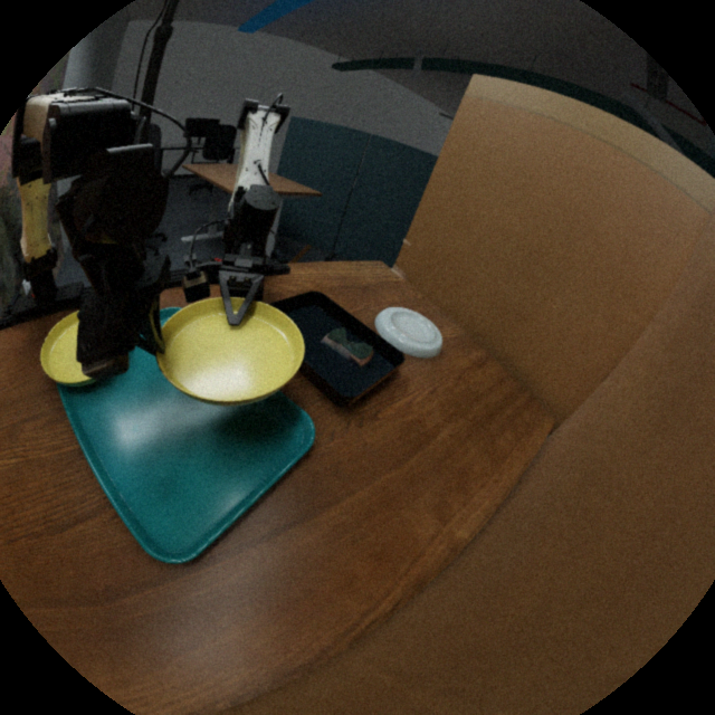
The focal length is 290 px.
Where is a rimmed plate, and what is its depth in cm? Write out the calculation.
Pixel: (426, 344)
Opposite edges: (382, 311), (439, 353)
Span in pixels = √((439 − 382)² + (353 − 311)²) = 71 px
Real span ≈ 17.5 cm
Depth = focal length × real span ÷ span in pixels = 290 × 17.5 ÷ 71 = 71.5 cm
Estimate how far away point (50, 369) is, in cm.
28.9
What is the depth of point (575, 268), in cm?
53.7
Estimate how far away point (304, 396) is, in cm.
47.4
